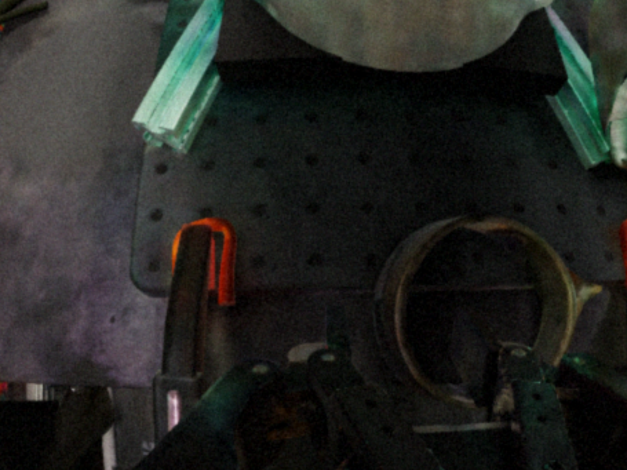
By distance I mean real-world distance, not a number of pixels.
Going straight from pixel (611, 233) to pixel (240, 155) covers 19.6 centimeters.
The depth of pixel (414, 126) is 23.0 centimeters.
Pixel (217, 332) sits 21.2 centimeters from the camera.
